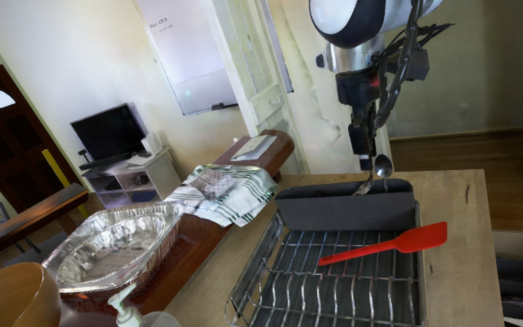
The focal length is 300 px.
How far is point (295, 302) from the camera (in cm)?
60.8
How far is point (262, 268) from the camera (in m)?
0.669
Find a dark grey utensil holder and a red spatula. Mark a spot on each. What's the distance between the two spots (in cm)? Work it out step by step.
Dark grey utensil holder: pixel (303, 205), depth ≈ 70.4 cm
Red spatula: pixel (413, 244), depth ≈ 51.3 cm
Gap across the image ≈ 16.4 cm
Depth gap = 70.4 − 51.3 = 19.1 cm
Total distance = √(gap across the image² + depth gap²) = √(16.4² + 19.1²) = 25.2 cm
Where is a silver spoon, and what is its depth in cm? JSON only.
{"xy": [384, 172], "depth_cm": 64.7}
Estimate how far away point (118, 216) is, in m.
0.789
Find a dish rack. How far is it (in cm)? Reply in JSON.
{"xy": [252, 275], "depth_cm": 63.0}
